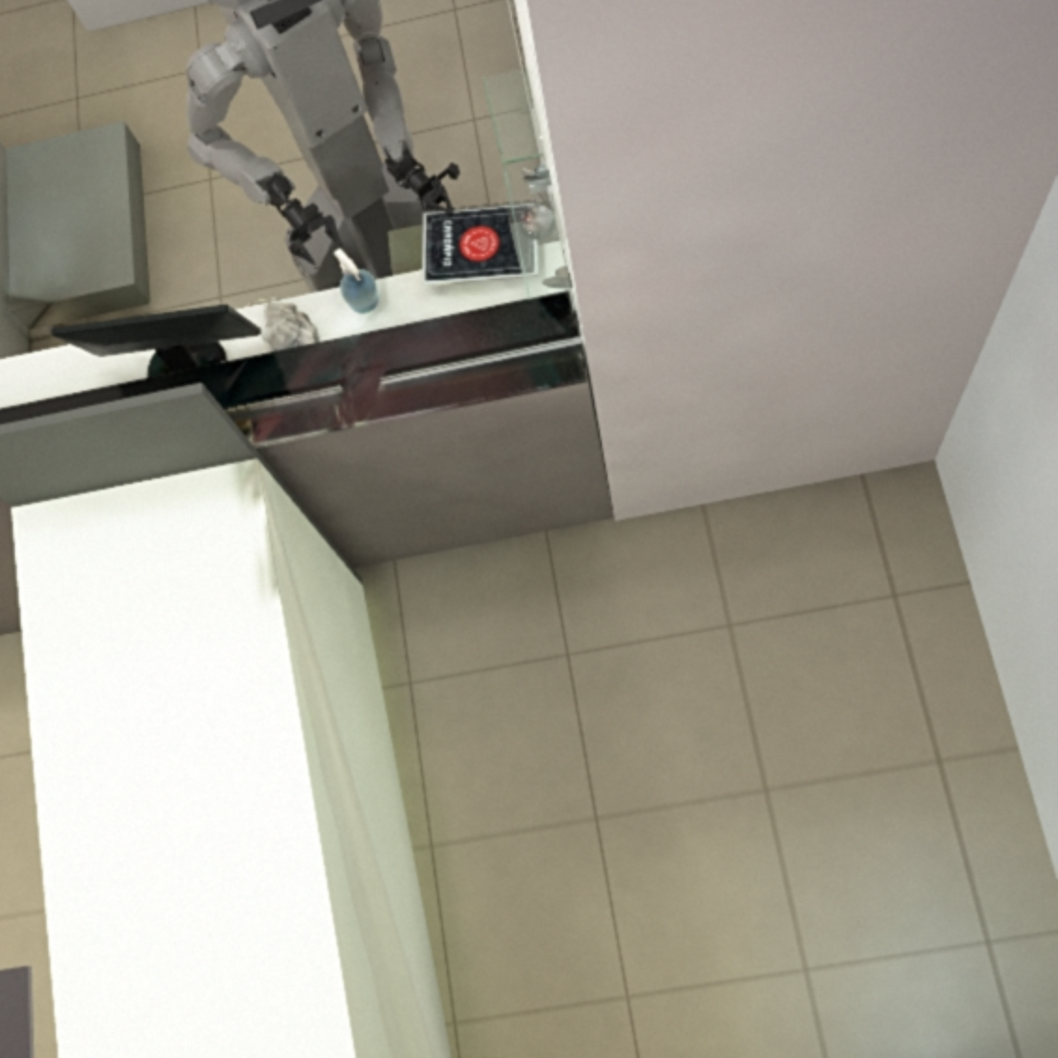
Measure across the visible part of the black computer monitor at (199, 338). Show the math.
Actual size ≈ 45.1 cm
Endpoints: (91, 353), (261, 330)
Apparent size = √((261 - 91)² + (353 - 330)²) = 172 px
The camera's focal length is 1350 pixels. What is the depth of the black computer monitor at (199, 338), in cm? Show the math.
Distance from the camera = focal length · actual size / apparent size = 1350 · 45.1 / 172 = 354.0 cm
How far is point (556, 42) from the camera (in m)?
2.256
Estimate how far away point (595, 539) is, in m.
4.486
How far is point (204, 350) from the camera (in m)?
3.660
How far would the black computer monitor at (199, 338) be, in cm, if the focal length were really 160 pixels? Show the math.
Distance from the camera = focal length · actual size / apparent size = 160 · 45.1 / 172 = 42.0 cm
